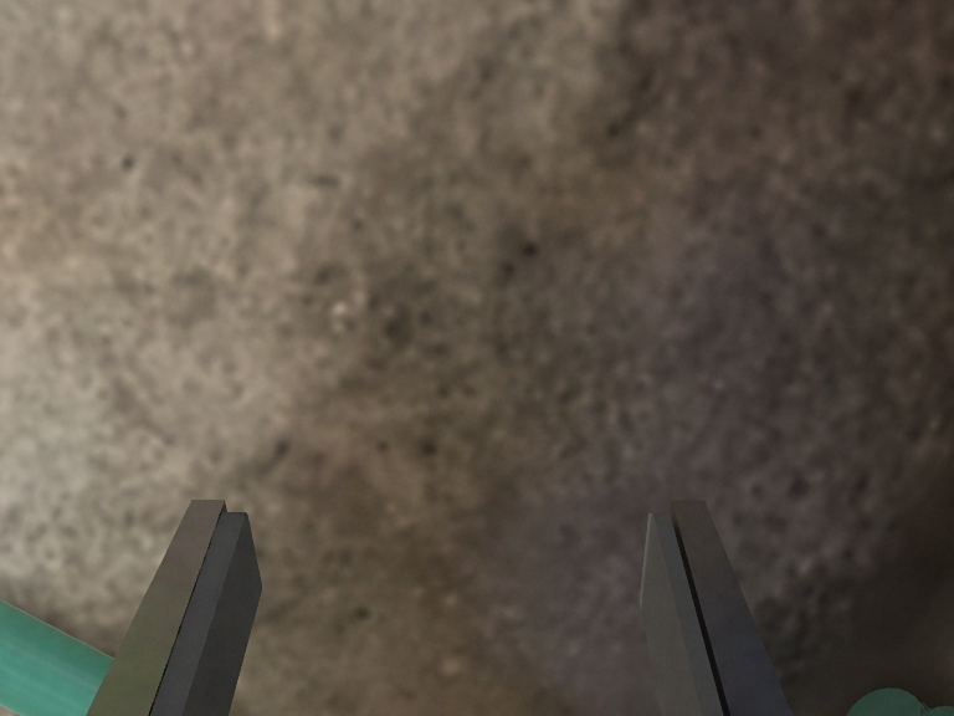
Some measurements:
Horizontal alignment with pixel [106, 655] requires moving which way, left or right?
It's left for pixel [106, 655].
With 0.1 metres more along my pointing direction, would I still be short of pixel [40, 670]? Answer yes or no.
No
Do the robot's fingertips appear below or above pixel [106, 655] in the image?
In the image, the robot's fingertips are above pixel [106, 655].
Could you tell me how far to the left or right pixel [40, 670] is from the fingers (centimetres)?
Around 11.6 centimetres to the left.
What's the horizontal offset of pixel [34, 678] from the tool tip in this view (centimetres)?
11.7 centimetres to the left, roughly.
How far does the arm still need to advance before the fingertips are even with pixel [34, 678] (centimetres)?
Still 6.8 centimetres.
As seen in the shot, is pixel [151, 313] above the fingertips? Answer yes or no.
Yes.
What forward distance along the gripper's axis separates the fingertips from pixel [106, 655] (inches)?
I'd say 3.2 inches.
